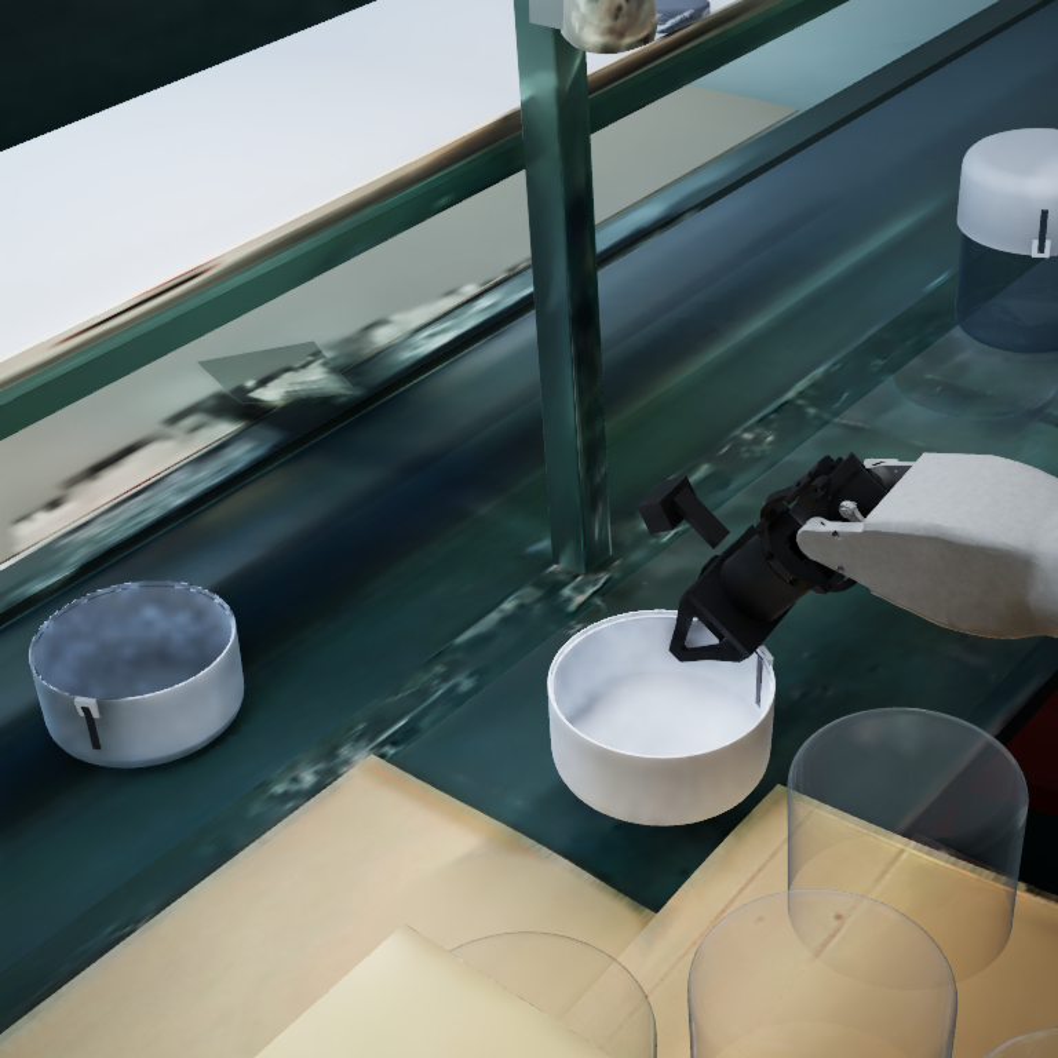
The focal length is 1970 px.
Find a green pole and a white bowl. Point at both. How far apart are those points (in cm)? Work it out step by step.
Green pole: pixel (572, 455), depth ≈ 174.3 cm
White bowl: pixel (653, 739), depth ≈ 153.3 cm
Gap in the image plane ≈ 23.7 cm
Depth gap = 174.3 - 153.3 = 21.0 cm
Straight-line distance = sqrt(gap in the image plane^2 + depth gap^2) = sqrt(23.7^2 + 21.0^2) = 31.7 cm
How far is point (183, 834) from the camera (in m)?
1.539
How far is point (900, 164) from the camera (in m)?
2.593
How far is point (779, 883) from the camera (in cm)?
142.9
